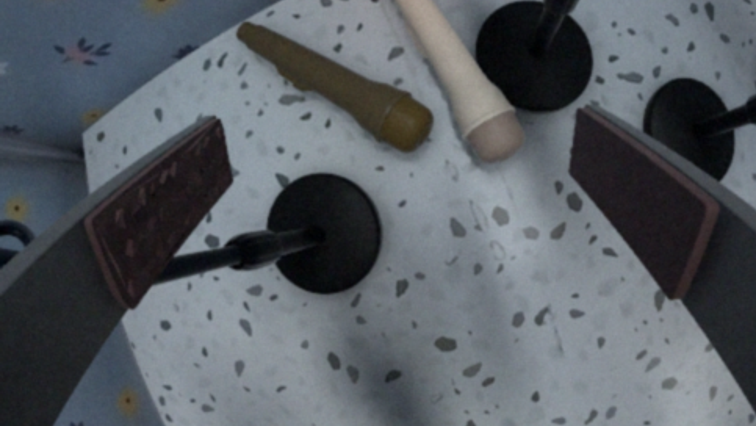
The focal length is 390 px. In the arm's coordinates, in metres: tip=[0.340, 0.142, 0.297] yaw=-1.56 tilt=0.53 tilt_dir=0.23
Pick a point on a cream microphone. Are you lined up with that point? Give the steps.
Cream microphone: at (482, 129)
Going straight down, the gripper lands at: (441, 187)
Error right in the picture ~ 0.035 m
Error up in the picture ~ 0.043 m
Picture right, in the arm's axes = (cos(yaw), sin(yaw)) = (cos(-1.56), sin(-1.56)) = (0.011, -1.000)
Picture up, in the arm's axes = (-sin(yaw), cos(yaw)) = (1.000, 0.011)
Move = error right * picture right + error up * picture up = 0.035 * (0.011, -1.000) + 0.043 * (1.000, 0.011) = (0.043, -0.035) m
Goal = tip + move = (0.340, 0.142) + (0.043, -0.035) = (0.383, 0.107) m
Distance to move = sqrt(0.043**2 + (-0.035)**2) = 0.055 m
Lined up (within 0.02 m)? 0.055 >= 0.02, so no
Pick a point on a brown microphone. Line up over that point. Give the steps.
Brown microphone: at (382, 110)
Going straight down, the gripper lands at: (441, 187)
Error right in the picture ~ -0.043 m
Error up in the picture ~ 0.060 m
Picture right, in the arm's axes = (cos(yaw), sin(yaw)) = (cos(-1.56), sin(-1.56)) = (0.011, -1.000)
Picture up, in the arm's axes = (-sin(yaw), cos(yaw)) = (1.000, 0.011)
Move = error right * picture right + error up * picture up = -0.043 * (0.011, -1.000) + 0.060 * (1.000, 0.011) = (0.060, 0.044) m
Goal = tip + move = (0.340, 0.142) + (0.060, 0.044) = (0.400, 0.186) m
Distance to move = sqrt(0.060**2 + 0.044**2) = 0.074 m
Already lined up (within 0.02 m)? 0.074 >= 0.02, so no
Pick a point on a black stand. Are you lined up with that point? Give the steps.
Black stand: at (337, 252)
Going straight down, the gripper lands at: (441, 187)
Error right in the picture ~ -0.094 m
Error up in the picture ~ -0.056 m
Picture right, in the arm's axes = (cos(yaw), sin(yaw)) = (cos(-1.56), sin(-1.56)) = (0.011, -1.000)
Picture up, in the arm's axes = (-sin(yaw), cos(yaw)) = (1.000, 0.011)
Move = error right * picture right + error up * picture up = -0.094 * (0.011, -1.000) + (-0.056) * (1.000, 0.011) = (-0.057, 0.093) m
Goal = tip + move = (0.340, 0.142) + (-0.057, 0.093) = (0.283, 0.235) m
Distance to move = sqrt((-0.057)**2 + 0.093**2) = 0.109 m
Lined up (within 0.02 m)? 0.109 >= 0.02, so no
